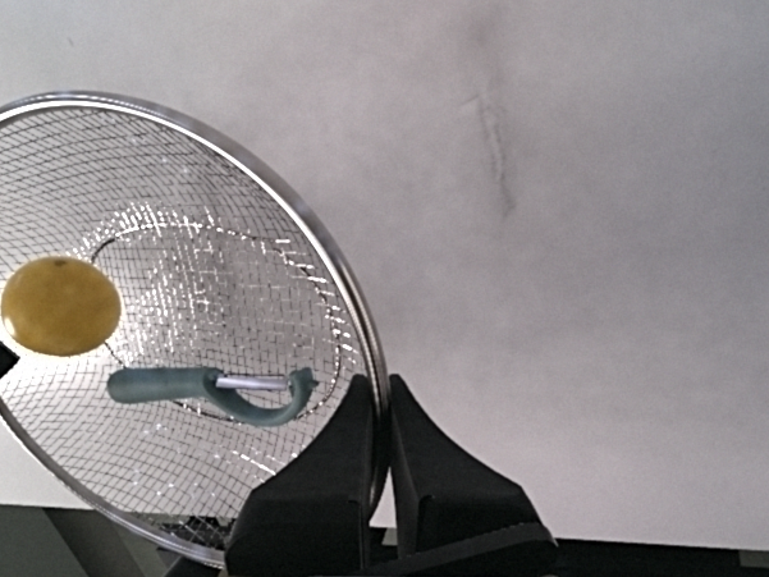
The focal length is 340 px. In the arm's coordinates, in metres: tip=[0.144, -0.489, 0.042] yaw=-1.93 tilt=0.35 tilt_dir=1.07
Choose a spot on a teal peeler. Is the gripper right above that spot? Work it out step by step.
Teal peeler: pixel (158, 389)
Going straight down, the gripper lands at: (421, 318)
Gap right in the image ≈ -0.146 m
Gap up in the image ≈ -0.036 m
Image right, in the arm's axes = (cos(yaw), sin(yaw)) = (cos(-1.93), sin(-1.93)) = (-0.352, -0.936)
Image up, in the arm's axes = (-sin(yaw), cos(yaw)) = (0.936, -0.352)
Move = gap right · image right + gap up · image up = -0.146 · (-0.352, -0.936) + (-0.036) · (0.936, -0.352) = (0.018, 0.149) m
New position = tip + move = (0.144, -0.489) + (0.018, 0.149) = (0.162, -0.340) m
Distance to move = √(0.018² + 0.149²) = 0.150 m
Lined up (within 0.02 m)? 0.150 ≥ 0.02, so no
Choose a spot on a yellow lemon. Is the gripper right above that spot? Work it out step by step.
Yellow lemon: pixel (76, 308)
Going straight down, the gripper lands at: (421, 318)
Gap right in the image ≈ -0.183 m
Gap up in the image ≈ 0.016 m
Image right, in the arm's axes = (cos(yaw), sin(yaw)) = (cos(-1.93), sin(-1.93)) = (-0.352, -0.936)
Image up, in the arm's axes = (-sin(yaw), cos(yaw)) = (0.936, -0.352)
Move = gap right · image right + gap up · image up = -0.183 · (-0.352, -0.936) + 0.016 · (0.936, -0.352) = (0.079, 0.166) m
New position = tip + move = (0.144, -0.489) + (0.079, 0.166) = (0.223, -0.323) m
Distance to move = √(0.079² + 0.166²) = 0.184 m
Lined up (within 0.02 m)? 0.184 ≥ 0.02, so no
